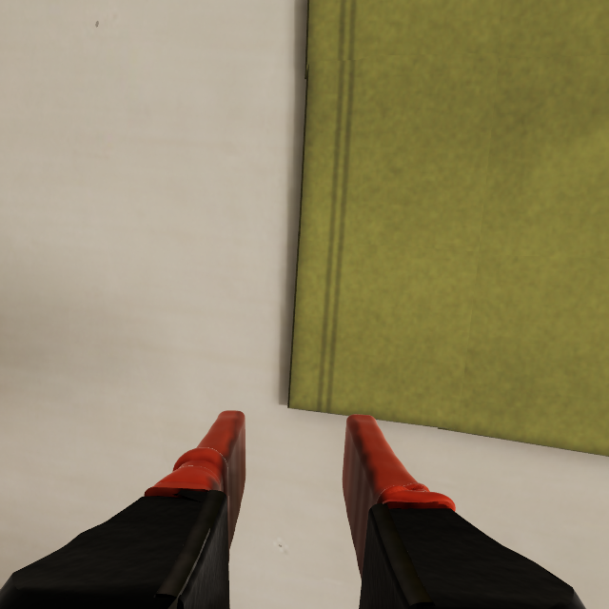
Operator: Kindly provide the distance between the spot at pixel (252,65) and the spot at pixel (167,399). Give it in centimetres. Answer in a sentence.
Robot: Measured point to point, the spot at pixel (252,65) and the spot at pixel (167,399) are 15.8 centimetres apart.
Operator: How far off is the spot at pixel (173,47) from whoever took this picture, in centimetres? Answer in a sentence.
Robot: The z-distance from the camera to the spot at pixel (173,47) is 19.7 centimetres.
Operator: How far is the spot at pixel (405,376) from me, looking through this camera, in centimetres? Answer in a sentence.
Robot: The camera's distance to the spot at pixel (405,376) comes out to 19.0 centimetres.
Operator: Judging from the image, how far is the spot at pixel (405,376) from the spot at pixel (150,50), in centimetres? Answer in a sentence.
Robot: distance from the spot at pixel (405,376) to the spot at pixel (150,50) is roughly 18.2 centimetres
Operator: Does the spot at pixel (335,244) fall at a range of less than 10 centimetres from the camera?
Robot: no
